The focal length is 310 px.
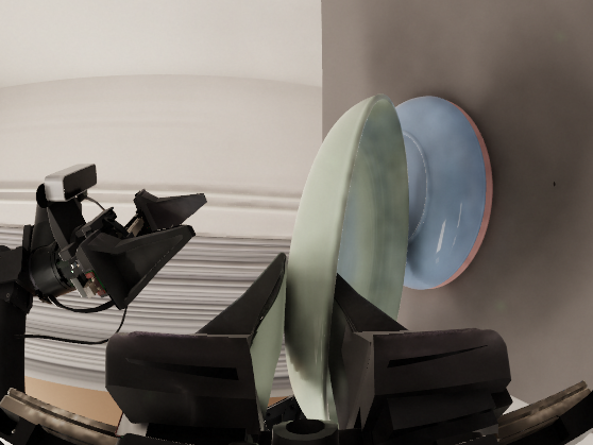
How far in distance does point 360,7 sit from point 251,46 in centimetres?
65.5

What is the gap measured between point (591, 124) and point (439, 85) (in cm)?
16.8

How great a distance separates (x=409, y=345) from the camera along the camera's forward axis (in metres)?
0.051

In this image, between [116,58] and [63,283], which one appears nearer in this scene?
[63,283]

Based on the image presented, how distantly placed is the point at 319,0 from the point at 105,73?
0.935m

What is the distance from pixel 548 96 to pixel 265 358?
0.742 ft

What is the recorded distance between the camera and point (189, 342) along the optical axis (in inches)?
1.99

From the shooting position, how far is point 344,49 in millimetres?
491

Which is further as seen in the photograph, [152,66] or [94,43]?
[152,66]

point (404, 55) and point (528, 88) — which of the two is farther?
point (404, 55)

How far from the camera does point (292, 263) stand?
3.96 inches

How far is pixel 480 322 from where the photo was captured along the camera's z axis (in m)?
0.212

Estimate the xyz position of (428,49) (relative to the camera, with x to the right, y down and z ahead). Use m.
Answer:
(0.142, -0.182, 0.270)

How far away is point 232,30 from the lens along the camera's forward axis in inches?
33.37

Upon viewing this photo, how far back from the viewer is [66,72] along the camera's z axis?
37.08 inches

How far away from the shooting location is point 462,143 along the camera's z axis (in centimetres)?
21.1

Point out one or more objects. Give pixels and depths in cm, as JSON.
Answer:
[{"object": "green plate", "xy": [358, 220], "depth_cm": 19.4}, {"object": "pink plate", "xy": [486, 156], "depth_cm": 20.8}]

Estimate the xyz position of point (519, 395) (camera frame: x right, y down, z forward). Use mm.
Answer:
(163, 128, 159)
